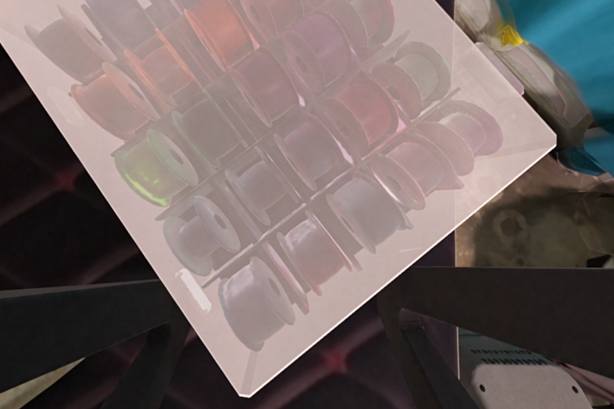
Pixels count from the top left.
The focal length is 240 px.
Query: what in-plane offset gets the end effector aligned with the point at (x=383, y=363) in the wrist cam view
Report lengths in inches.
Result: 1.6 to the right, 1.7 down
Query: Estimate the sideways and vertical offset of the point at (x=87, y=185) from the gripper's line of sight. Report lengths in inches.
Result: 3.6 to the left, 1.3 up
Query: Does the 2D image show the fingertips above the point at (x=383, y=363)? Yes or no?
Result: Yes
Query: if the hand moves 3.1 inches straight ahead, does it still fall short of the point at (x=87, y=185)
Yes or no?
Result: No
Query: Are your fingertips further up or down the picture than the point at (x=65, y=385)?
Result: Up
